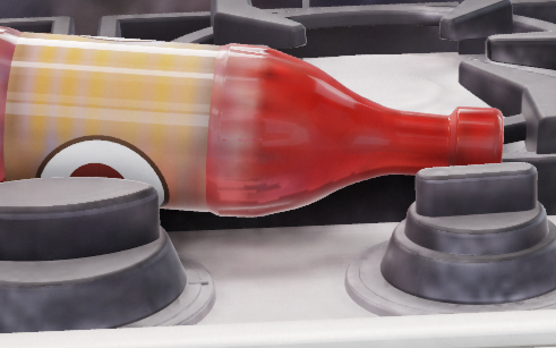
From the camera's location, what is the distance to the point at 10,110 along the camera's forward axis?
0.409 meters

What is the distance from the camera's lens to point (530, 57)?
0.499 m

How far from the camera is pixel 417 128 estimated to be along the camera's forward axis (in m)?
0.416

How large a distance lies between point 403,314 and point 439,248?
0.048ft

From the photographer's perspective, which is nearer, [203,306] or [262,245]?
[203,306]

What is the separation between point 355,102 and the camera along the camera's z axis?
1.365ft

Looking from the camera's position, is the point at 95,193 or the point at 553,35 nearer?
the point at 95,193

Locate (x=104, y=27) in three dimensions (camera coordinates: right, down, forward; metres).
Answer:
(-0.044, -0.037, 0.550)

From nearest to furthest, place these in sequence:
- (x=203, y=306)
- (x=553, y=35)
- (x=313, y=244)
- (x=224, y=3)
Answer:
(x=203, y=306)
(x=313, y=244)
(x=553, y=35)
(x=224, y=3)

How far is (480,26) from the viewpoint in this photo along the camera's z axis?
52.5cm

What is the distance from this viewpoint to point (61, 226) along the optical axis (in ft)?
1.290

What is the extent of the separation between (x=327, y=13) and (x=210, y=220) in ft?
0.402

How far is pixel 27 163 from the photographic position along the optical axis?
411mm

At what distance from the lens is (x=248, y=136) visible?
1.333 ft

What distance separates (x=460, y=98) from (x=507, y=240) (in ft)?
0.365

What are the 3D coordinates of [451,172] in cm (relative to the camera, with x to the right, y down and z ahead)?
(3.2, 0.0, 40.2)
